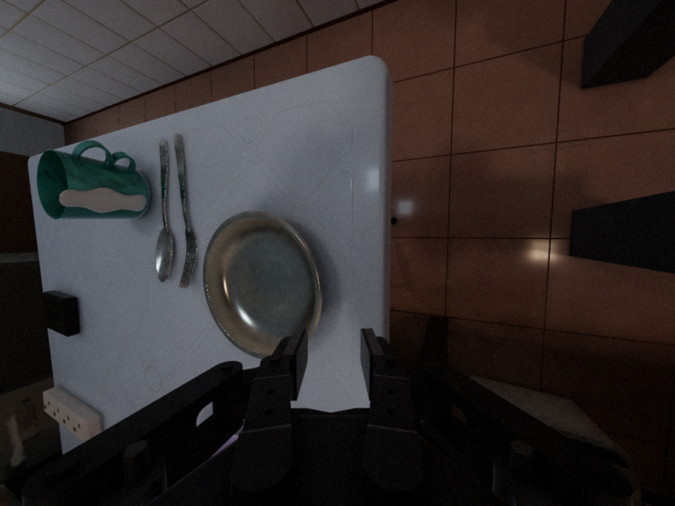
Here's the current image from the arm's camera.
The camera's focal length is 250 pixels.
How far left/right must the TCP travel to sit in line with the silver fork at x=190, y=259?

Left 8.2 inches.

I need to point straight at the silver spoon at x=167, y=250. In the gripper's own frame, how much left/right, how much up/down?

Left 10.1 inches and up 1.8 inches.

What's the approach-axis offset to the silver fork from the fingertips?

8.3 inches.

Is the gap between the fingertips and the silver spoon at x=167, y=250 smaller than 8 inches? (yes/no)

No.

